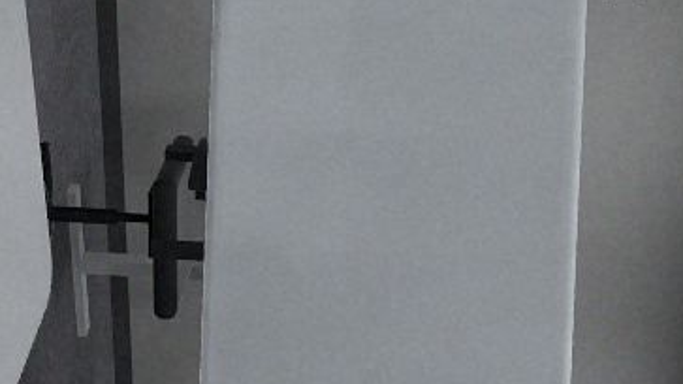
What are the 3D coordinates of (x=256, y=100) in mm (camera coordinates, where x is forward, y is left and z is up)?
(167, 12, 13)

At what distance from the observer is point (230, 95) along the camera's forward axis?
0.548 feet

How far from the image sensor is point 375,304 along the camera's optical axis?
0.545ft

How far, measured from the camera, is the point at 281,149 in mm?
167

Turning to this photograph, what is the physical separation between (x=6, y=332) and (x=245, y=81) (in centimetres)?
70.1

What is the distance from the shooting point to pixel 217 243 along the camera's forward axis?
0.167m

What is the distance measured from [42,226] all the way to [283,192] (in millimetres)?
777

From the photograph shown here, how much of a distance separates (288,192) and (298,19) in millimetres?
24

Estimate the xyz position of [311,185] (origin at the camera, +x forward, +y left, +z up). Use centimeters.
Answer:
(16.7, 0.4, 0.1)

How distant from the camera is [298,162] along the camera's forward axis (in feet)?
0.547

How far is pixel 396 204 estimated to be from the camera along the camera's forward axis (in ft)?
0.545

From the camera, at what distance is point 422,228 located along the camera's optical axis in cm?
16.6

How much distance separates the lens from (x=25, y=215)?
859mm

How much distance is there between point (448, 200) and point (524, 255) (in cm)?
1.3

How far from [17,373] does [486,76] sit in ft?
2.470

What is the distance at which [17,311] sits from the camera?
33.50 inches

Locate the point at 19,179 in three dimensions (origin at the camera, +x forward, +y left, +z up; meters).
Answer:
(0.839, 0.226, 0.009)

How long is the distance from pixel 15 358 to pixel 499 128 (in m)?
0.743
